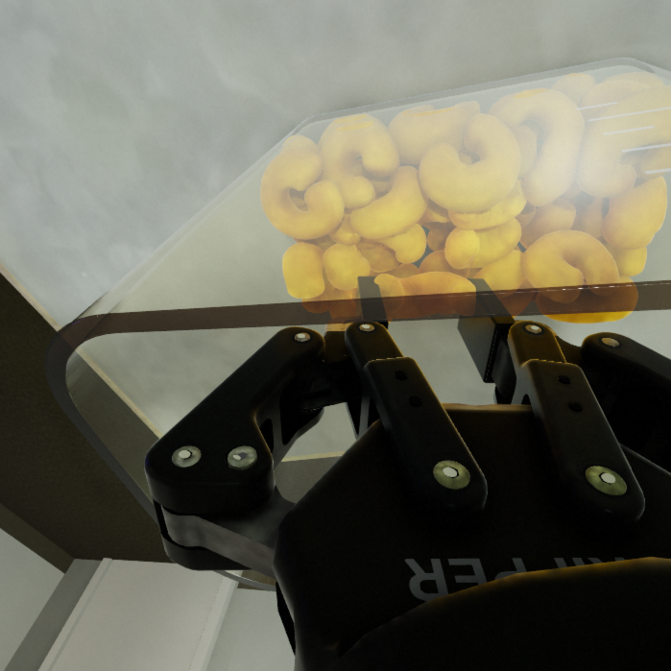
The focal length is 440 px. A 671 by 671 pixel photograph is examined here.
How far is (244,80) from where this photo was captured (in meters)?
0.184

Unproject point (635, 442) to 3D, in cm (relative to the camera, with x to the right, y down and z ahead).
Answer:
(8.0, 2.8, 12.0)

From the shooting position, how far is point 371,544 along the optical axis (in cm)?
7.0

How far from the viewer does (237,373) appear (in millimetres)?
104

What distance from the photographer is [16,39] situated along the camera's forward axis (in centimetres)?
19.0

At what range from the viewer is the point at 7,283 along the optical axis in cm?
140.8

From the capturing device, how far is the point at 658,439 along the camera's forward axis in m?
0.109

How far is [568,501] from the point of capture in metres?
0.074

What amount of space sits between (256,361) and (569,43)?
158 millimetres

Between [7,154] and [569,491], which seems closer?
[569,491]

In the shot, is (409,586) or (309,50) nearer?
(409,586)

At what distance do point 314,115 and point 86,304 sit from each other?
0.203 m

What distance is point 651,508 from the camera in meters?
0.077

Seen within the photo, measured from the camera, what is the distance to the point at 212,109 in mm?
194

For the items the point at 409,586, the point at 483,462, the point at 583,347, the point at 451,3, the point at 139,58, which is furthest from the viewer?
the point at 139,58

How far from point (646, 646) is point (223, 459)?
0.212 feet

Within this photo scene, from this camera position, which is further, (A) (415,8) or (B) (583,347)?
(A) (415,8)

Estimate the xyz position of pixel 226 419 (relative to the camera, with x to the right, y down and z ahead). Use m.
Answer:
(-0.023, 0.017, 0.091)

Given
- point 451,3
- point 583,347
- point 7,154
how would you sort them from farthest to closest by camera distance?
point 7,154 > point 451,3 > point 583,347

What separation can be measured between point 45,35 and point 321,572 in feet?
0.789

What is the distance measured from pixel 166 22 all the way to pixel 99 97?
0.167ft

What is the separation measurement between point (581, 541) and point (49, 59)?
26.0 cm

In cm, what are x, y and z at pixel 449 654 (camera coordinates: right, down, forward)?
(1.0, 2.8, 4.0)
